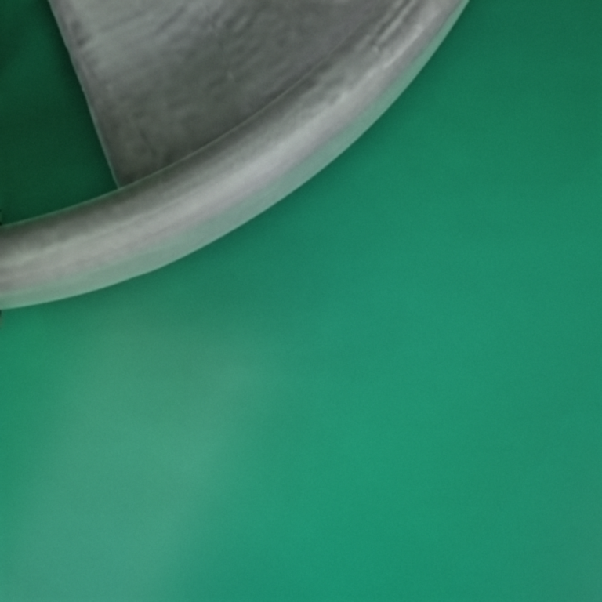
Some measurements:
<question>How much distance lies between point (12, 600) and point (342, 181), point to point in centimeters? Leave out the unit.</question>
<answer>14.3</answer>
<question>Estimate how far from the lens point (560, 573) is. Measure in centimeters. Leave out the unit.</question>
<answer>18.8</answer>
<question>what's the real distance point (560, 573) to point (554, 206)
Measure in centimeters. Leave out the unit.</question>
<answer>9.8</answer>
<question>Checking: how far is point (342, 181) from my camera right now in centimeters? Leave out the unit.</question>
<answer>18.6</answer>
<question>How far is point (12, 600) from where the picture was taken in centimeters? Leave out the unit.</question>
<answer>18.8</answer>
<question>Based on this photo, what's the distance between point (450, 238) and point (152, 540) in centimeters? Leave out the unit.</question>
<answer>11.4</answer>
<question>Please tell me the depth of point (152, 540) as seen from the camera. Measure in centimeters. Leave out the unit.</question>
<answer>18.8</answer>
